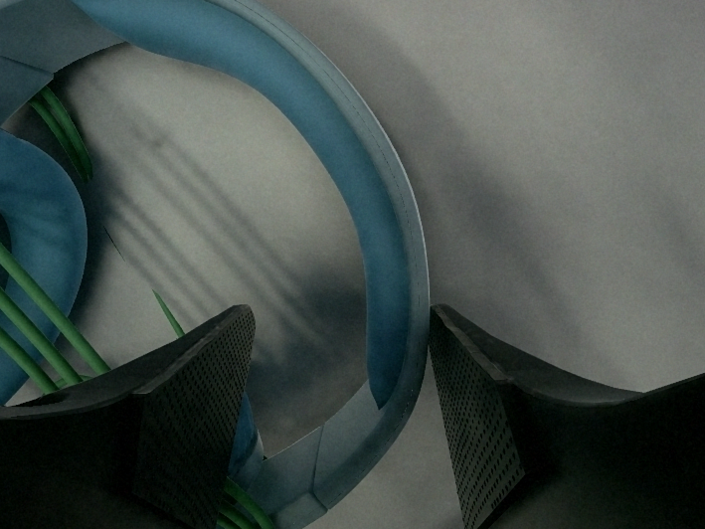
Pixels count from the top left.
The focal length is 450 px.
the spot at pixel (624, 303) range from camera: 6.8 in
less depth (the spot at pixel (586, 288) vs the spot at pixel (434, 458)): the spot at pixel (586, 288)
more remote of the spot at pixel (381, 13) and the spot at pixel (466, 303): the spot at pixel (466, 303)
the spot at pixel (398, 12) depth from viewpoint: 5.9 in
